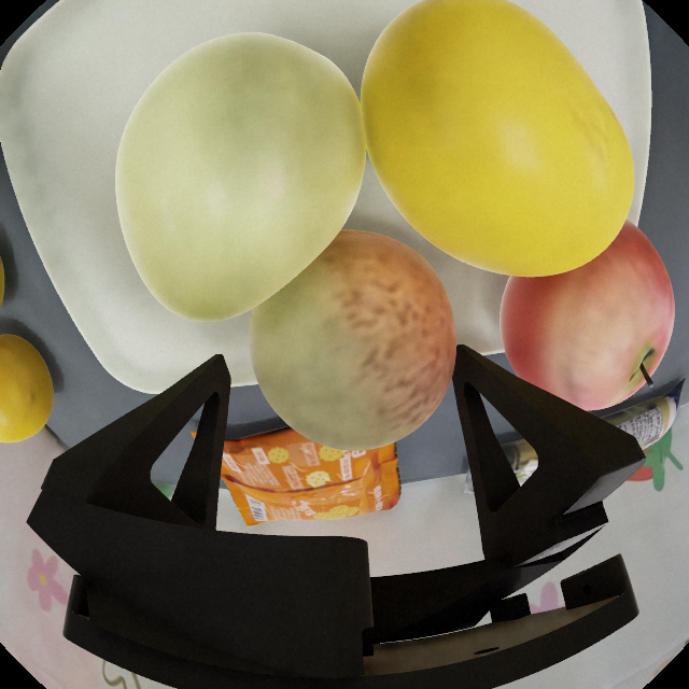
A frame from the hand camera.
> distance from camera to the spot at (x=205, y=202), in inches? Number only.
2
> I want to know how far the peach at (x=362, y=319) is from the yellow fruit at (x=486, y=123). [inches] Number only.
2
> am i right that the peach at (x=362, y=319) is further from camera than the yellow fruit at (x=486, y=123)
yes
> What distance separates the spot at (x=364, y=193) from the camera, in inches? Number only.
4
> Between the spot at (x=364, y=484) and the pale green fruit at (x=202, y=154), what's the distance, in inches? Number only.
9
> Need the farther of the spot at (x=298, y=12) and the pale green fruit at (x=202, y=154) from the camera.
spot at (x=298, y=12)
